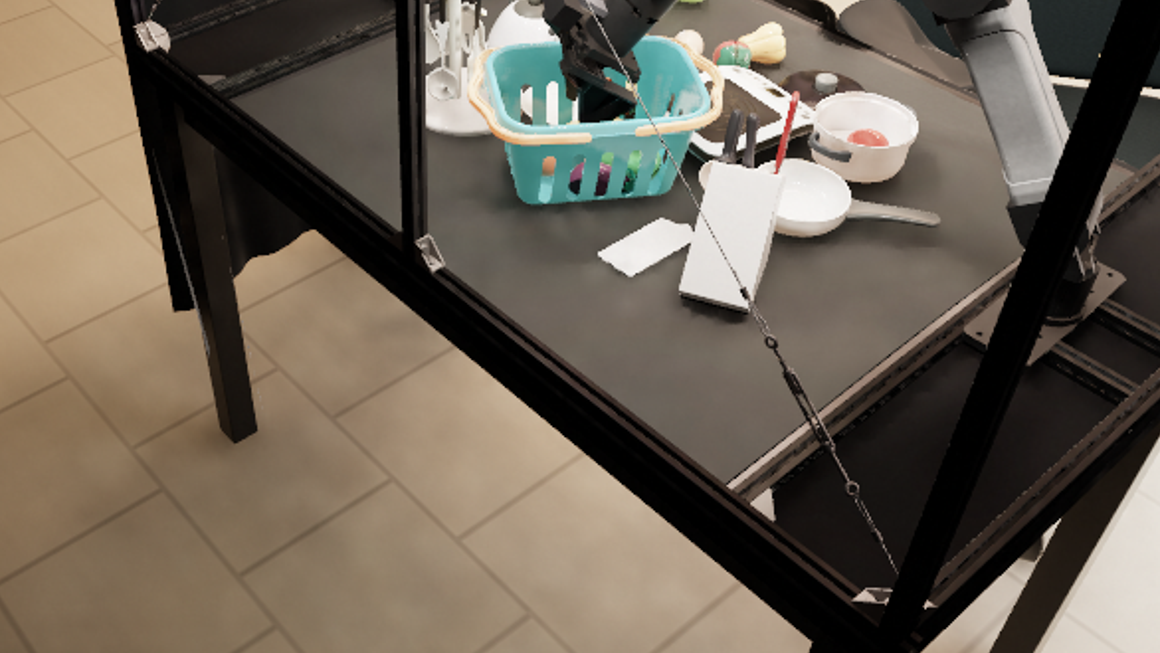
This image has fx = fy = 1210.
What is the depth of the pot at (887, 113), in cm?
130.9
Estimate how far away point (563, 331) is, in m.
1.230
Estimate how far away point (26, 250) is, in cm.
253.9
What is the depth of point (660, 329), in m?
1.230
